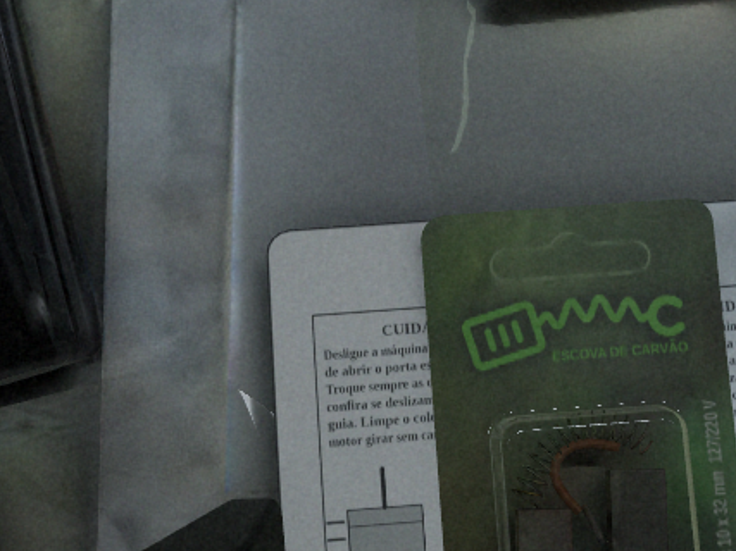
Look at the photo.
Q: Distance of the spot at (138,284) from camera < 33 cm? (Y/N)
A: Y
Q: Estimate how far from the lens the spot at (290,209) is. (in centimeters) Roughly is fine.
A: Close to 25 cm.
Q: What distance separates the spot at (190,138) from the camera? (in centimeters) Roughly is fine.
A: That's 26 cm.
Q: I want to know how far the spot at (324,62) is from the camera. (in centimeters) Roughly is fine.
A: That's 26 cm.
Q: Tell me the distance between the camera and the spot at (128,364). (in centimeters) Roughly is fine.
A: The depth is 25 cm.
Q: What's the camera depth reading for the spot at (11,140)? (in centimeters) Roughly is fine.
A: 25 cm.
Q: I need to know: is the spot at (138,176) over 41 cm from the camera? (Y/N)
A: N
